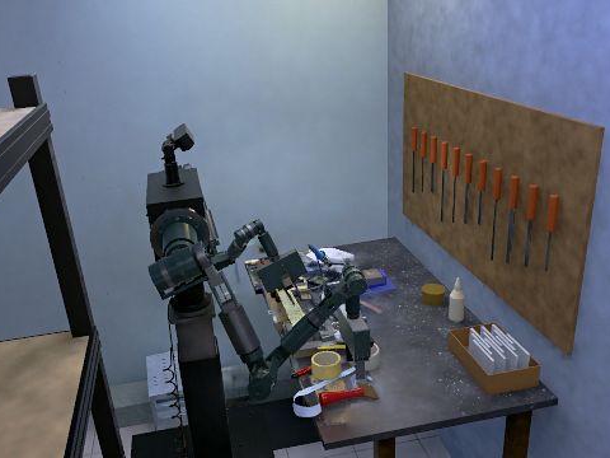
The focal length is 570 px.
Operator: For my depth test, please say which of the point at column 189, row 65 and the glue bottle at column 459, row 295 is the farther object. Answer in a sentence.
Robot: Between the point at column 189, row 65 and the glue bottle at column 459, row 295, the one lying at greater depth is the point at column 189, row 65.
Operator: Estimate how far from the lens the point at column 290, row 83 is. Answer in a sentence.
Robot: The point at column 290, row 83 is at a depth of 2.55 metres.
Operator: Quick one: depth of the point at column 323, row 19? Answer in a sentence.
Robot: The point at column 323, row 19 sits 2.48 metres from the camera.
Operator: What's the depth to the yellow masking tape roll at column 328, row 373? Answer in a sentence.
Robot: In camera coordinates, the yellow masking tape roll at column 328, row 373 has a depth of 1.73 metres.
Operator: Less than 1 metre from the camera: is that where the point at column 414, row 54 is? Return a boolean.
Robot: false
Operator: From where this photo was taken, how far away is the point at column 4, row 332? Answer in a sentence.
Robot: Seen from the camera, the point at column 4, row 332 lies at a depth of 2.65 metres.
